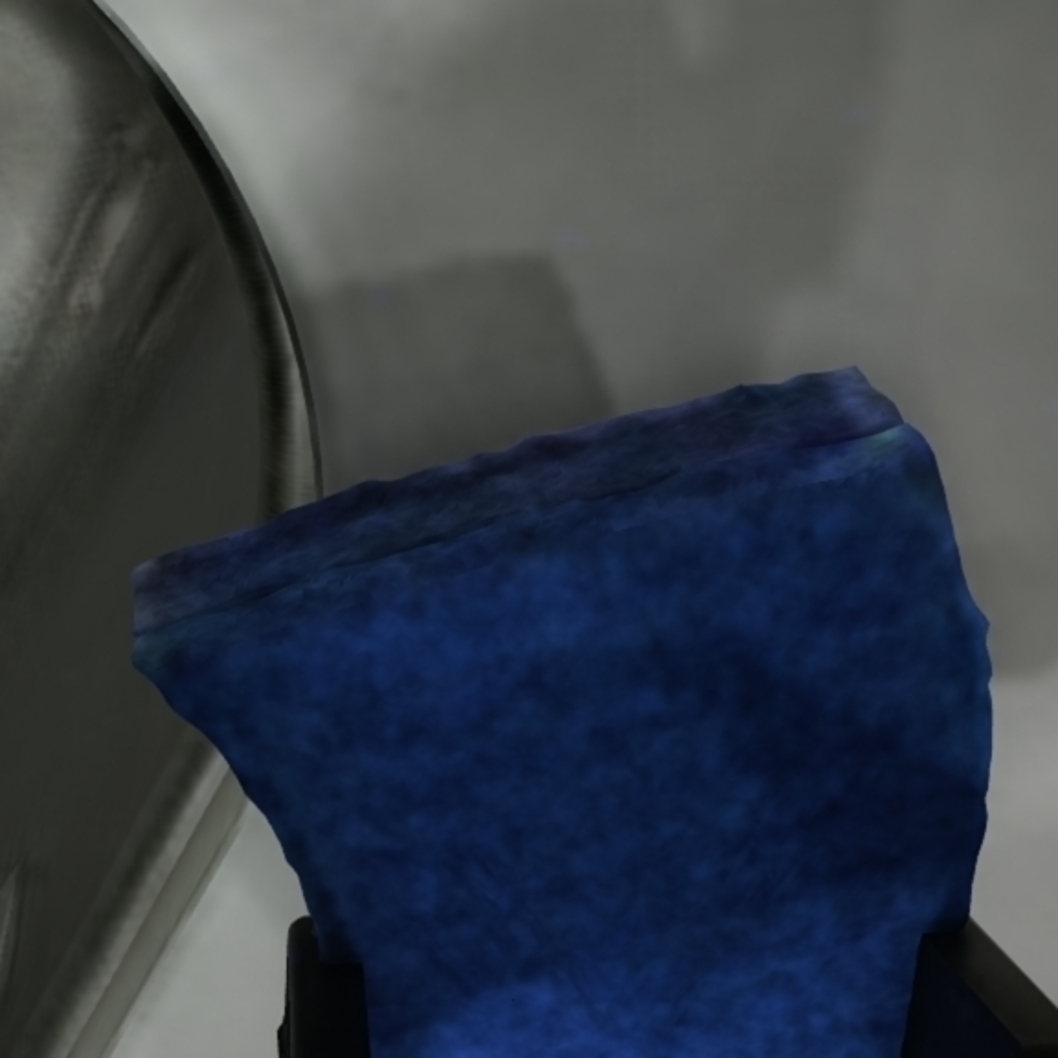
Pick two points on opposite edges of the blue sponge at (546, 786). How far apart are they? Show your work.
True span ≈ 6.4 cm
Endpoints: (283, 851), (990, 679)
Apparent span = sqrt((990 - 283)^2 + (851 - 679)^2) = 728 px
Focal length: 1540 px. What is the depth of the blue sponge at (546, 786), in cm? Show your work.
Distance = focal length * true span / apparent span = 1540 * 6.4 / 728 = 13.5 cm
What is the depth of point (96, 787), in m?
0.266
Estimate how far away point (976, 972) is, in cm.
13.8
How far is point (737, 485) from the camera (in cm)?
12.8
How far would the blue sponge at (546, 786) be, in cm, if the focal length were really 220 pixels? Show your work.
Distance = focal length * true span / apparent span = 220 * 6.4 / 728 = 1.9 cm
